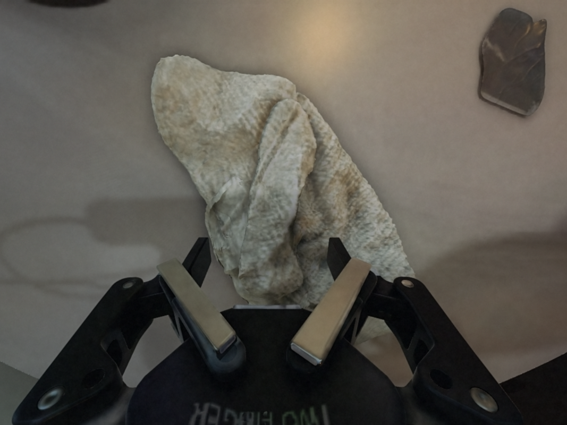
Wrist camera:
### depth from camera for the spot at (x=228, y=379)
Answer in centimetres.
The depth is 6.5 centimeters.

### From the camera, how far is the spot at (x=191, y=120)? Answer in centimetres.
About 14.5 centimeters.

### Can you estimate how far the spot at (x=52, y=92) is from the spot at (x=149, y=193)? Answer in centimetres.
Close to 9.4 centimeters.

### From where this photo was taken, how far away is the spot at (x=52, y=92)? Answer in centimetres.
I'd say 14.6 centimeters.

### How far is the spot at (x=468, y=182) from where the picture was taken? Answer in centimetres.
I'd estimate 19.6 centimeters.

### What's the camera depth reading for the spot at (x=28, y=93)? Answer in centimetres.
The spot at (x=28, y=93) sits about 14.5 centimeters away.

